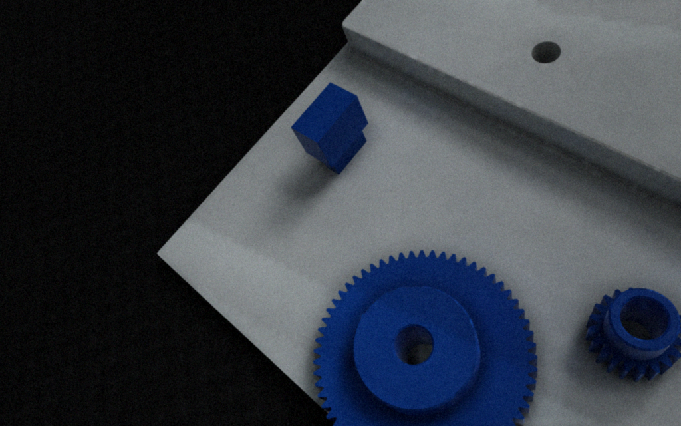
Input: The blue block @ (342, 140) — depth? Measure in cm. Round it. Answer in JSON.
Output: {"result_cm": 19}
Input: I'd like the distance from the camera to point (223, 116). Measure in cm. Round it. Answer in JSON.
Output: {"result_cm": 24}
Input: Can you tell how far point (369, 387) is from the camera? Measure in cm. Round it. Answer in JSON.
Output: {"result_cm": 15}
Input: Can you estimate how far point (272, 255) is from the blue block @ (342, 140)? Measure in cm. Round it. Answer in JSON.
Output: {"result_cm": 5}
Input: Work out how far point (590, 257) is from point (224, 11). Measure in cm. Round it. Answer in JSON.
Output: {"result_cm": 20}
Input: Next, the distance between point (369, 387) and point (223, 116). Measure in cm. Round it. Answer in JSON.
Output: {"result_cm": 14}
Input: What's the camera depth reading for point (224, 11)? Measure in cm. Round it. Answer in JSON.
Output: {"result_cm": 27}
